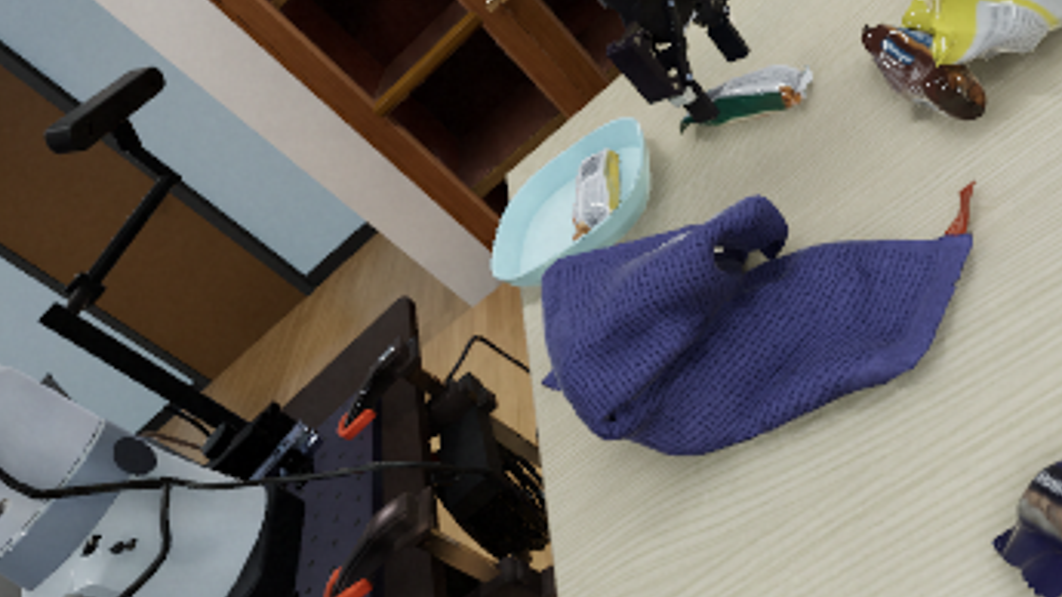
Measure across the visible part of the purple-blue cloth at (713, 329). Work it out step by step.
True size: about 23.5 cm
Opposite edges: (545, 384), (972, 246)
Apparent size = sqrt((972 - 545)^2 + (384 - 246)^2) = 449 px
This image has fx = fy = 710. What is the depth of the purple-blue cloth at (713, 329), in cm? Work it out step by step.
Distance from the camera = focal length * true size / apparent size = 710 * 23.5 / 449 = 37.2 cm
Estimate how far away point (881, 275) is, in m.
0.386
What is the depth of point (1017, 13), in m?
0.398
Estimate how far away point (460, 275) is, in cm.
239.8
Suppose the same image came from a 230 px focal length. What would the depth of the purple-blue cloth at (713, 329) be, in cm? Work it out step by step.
Distance from the camera = focal length * true size / apparent size = 230 * 23.5 / 449 = 12.0 cm
